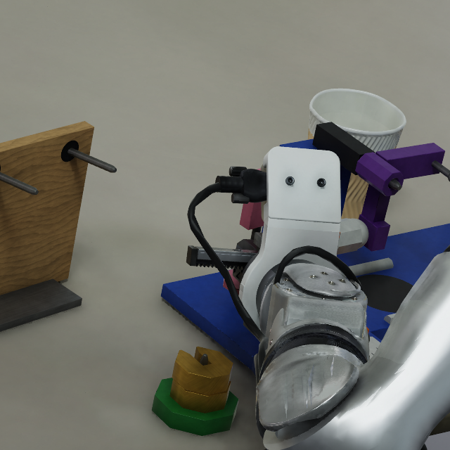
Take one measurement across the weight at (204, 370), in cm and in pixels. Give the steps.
Actual size ≈ 3.7 cm
Edge pixels: (174, 363), (230, 377)
Size in the image = sqrt((230 - 174)^2 + (377 - 363)^2) = 58 px
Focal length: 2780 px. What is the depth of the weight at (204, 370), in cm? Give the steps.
Distance from the camera = focal length * actual size / size in the image = 2780 * 3.7 / 58 = 177.3 cm
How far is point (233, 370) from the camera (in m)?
1.86
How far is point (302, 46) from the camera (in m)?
2.37
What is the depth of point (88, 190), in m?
2.06
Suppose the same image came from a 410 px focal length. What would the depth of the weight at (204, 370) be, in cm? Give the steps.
Distance from the camera = focal length * actual size / size in the image = 410 * 3.7 / 58 = 26.2 cm
